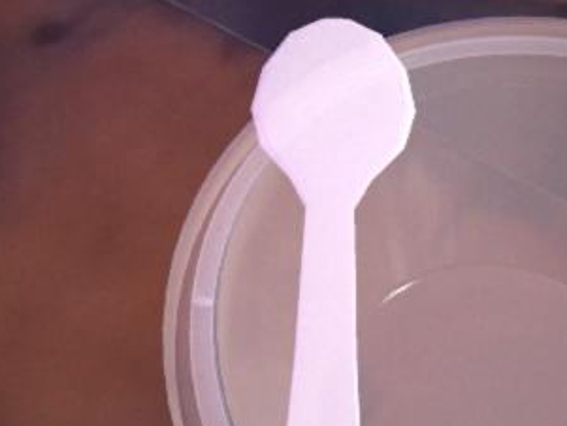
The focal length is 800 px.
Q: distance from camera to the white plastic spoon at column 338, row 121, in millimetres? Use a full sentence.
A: Relative to the camera, the white plastic spoon at column 338, row 121 sits at a depth of 146 mm.
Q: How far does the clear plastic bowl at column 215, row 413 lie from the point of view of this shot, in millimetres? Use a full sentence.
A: The clear plastic bowl at column 215, row 413 sits 133 mm from the camera.
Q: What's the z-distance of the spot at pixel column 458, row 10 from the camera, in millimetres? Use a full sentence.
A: The spot at pixel column 458, row 10 sits 297 mm from the camera.
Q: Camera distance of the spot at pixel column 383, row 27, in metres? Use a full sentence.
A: Relative to the camera, the spot at pixel column 383, row 27 sits at a depth of 0.321 m.
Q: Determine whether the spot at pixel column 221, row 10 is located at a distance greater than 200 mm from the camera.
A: yes
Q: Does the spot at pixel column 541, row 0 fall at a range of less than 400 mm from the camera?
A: yes
